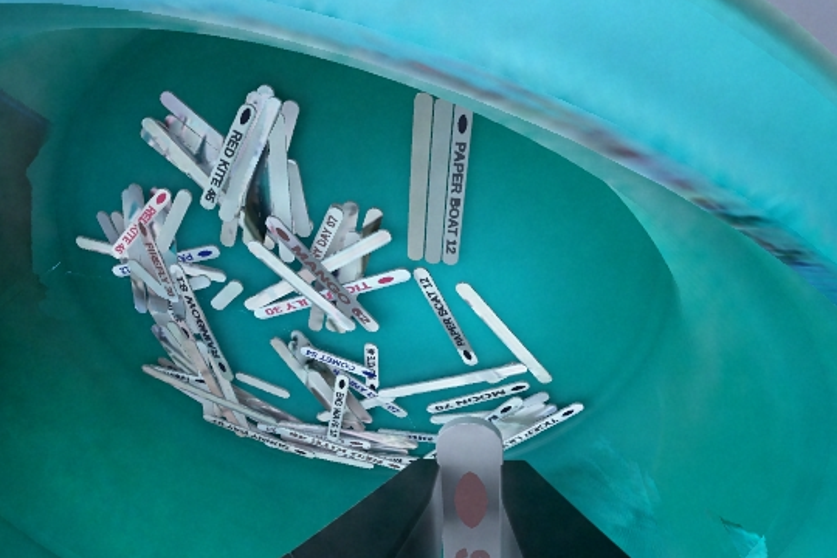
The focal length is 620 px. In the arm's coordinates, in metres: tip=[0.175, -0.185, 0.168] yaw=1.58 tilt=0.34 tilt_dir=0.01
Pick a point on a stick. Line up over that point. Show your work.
Stick: pixel (464, 349)
Going straight down, the gripper lands at: (484, 101)
Offset right in the image ~ -0.019 m
Offset up in the image ~ -0.239 m
Image right, in the arm's axes = (cos(yaw), sin(yaw)) = (cos(1.58), sin(1.58)) = (-0.009, 1.000)
Image up, in the arm's axes = (-sin(yaw), cos(yaw)) = (-1.000, -0.009)
Move = offset right * image right + offset up * image up = -0.019 * (-0.009, 1.000) + (-0.239) * (-1.000, -0.009) = (0.239, -0.017) m
Target = tip + move = (0.175, -0.185) + (0.239, -0.017) = (0.414, -0.202) m
Distance to move = sqrt(0.239**2 + (-0.017)**2) = 0.240 m
Lined up already (within 0.02 m)? 0.240 >= 0.02, so no
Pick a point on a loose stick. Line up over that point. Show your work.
Loose stick: pixel (413, 230)
Going straight down, the gripper lands at: (484, 101)
Offset right in the image ~ -0.046 m
Offset up in the image ~ -0.134 m
Image right, in the arm's axes = (cos(yaw), sin(yaw)) = (cos(1.58), sin(1.58)) = (-0.009, 1.000)
Image up, in the arm's axes = (-sin(yaw), cos(yaw)) = (-1.000, -0.009)
Move = offset right * image right + offset up * image up = -0.046 * (-0.009, 1.000) + (-0.134) * (-1.000, -0.009) = (0.134, -0.045) m
Target = tip + move = (0.175, -0.185) + (0.134, -0.045) = (0.309, -0.230) m
Distance to move = sqrt(0.134**2 + (-0.045)**2) = 0.141 m
Lined up already (within 0.02 m)? 0.141 >= 0.02, so no
